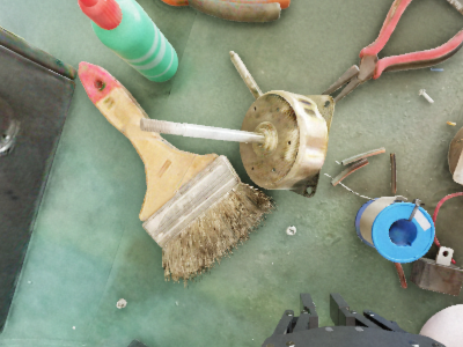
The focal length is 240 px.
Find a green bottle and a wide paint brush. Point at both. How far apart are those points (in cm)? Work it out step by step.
Green bottle: at (147, 54), depth ≈ 18.1 cm
Wide paint brush: at (184, 193), depth ≈ 21.3 cm
Offset across the image ≈ 10.7 cm
Depth offset = 21.3 − 18.1 = 3.2 cm
Distance = √(offset across the image² + depth offset²) = √(10.7² + 3.2²) = 11.2 cm
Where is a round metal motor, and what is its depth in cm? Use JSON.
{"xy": [308, 138], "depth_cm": 15.5}
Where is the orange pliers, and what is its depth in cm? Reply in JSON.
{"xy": [270, 2], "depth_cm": 20.4}
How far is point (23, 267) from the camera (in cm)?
24.4
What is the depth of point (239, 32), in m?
0.221
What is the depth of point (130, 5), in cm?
15.7
